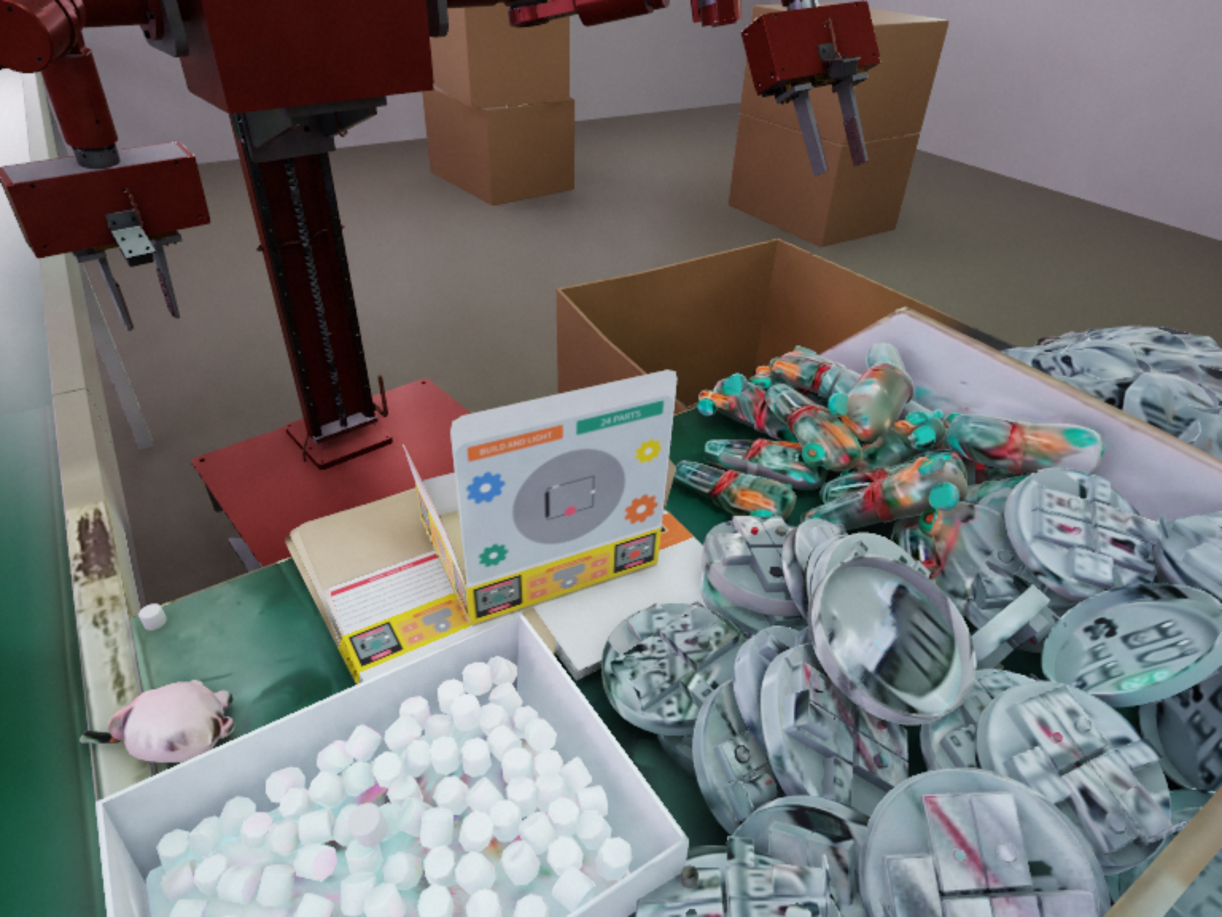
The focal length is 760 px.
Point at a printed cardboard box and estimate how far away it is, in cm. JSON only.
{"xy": [506, 526], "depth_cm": 56.6}
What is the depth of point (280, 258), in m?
1.368
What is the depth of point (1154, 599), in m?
0.547
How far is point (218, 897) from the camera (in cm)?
39.1
